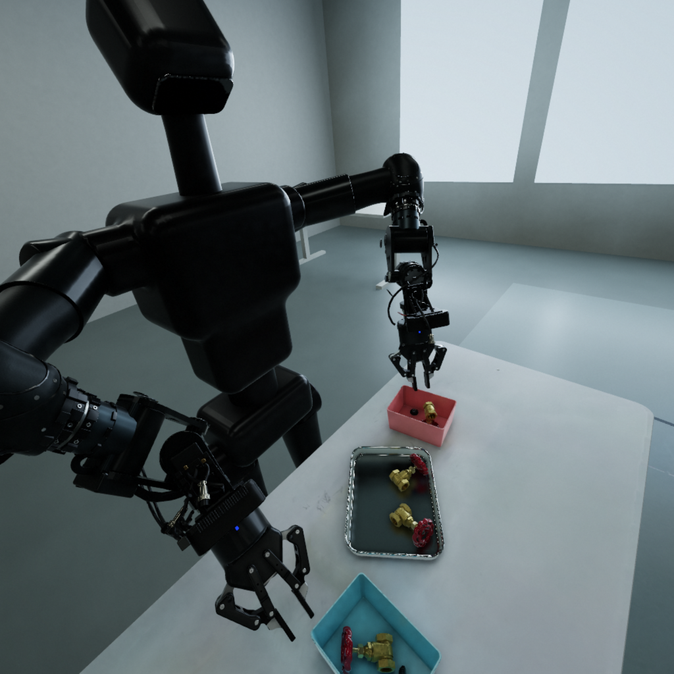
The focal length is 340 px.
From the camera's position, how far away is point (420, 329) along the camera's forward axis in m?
0.70

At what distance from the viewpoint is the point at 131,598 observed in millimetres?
1245

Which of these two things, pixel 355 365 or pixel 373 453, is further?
pixel 355 365

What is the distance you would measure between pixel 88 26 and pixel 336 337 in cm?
229.0

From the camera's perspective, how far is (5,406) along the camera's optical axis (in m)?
0.28

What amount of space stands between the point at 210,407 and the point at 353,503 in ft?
1.32

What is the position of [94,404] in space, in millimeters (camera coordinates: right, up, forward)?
(-260, -72, 365)

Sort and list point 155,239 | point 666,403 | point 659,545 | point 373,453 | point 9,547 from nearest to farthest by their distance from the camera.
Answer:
point 155,239, point 373,453, point 659,545, point 9,547, point 666,403

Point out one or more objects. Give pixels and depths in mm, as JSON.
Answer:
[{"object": "brass valve", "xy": [419, 531], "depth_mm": 589}]

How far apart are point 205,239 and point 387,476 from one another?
23.06 inches

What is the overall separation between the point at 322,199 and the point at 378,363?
168.5 centimetres

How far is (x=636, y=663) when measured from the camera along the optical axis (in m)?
0.99

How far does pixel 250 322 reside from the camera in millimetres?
686

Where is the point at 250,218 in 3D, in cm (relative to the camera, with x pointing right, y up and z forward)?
(-15.3, 21.0, 60.2)

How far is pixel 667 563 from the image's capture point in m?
1.19

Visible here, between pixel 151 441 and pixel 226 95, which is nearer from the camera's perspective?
pixel 151 441

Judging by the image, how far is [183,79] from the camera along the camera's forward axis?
0.44 meters

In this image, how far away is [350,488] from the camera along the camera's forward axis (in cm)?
69.3
